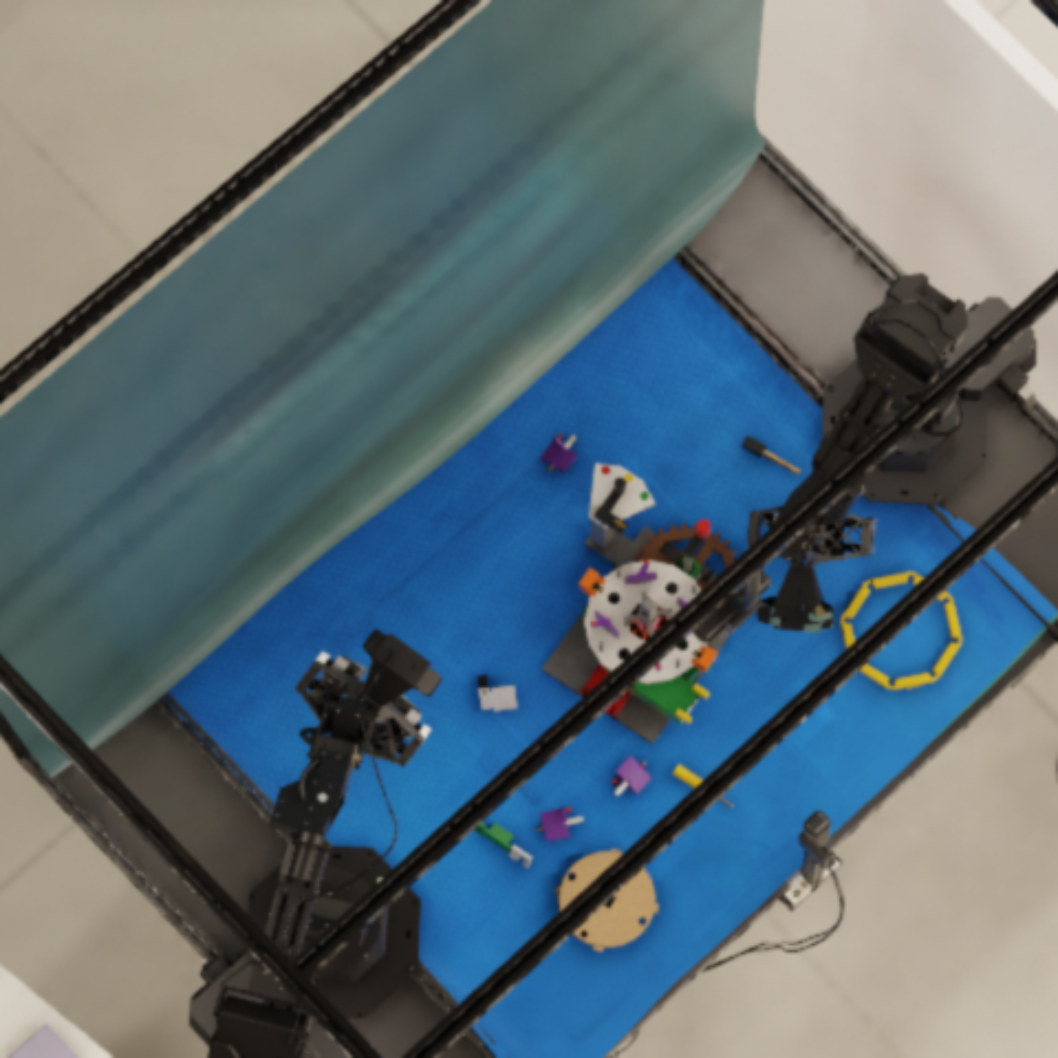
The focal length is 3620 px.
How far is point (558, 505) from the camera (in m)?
4.466
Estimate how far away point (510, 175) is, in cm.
400.7
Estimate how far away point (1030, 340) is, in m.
4.471
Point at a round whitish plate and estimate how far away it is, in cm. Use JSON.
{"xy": [644, 585], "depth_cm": 436.3}
